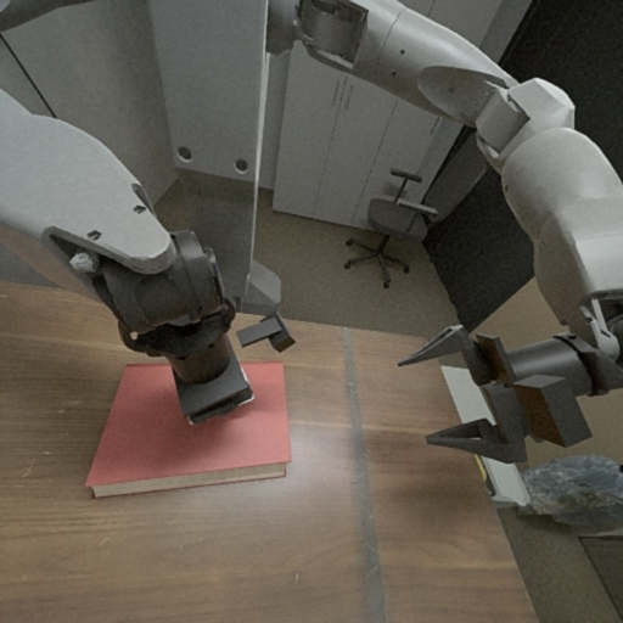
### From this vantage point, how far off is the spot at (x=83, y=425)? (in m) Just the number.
0.360

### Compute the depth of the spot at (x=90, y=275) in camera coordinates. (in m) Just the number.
0.223

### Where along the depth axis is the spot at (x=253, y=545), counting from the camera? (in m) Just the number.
0.318

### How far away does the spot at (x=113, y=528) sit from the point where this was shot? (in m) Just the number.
0.301

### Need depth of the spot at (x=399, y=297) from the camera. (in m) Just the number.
2.125

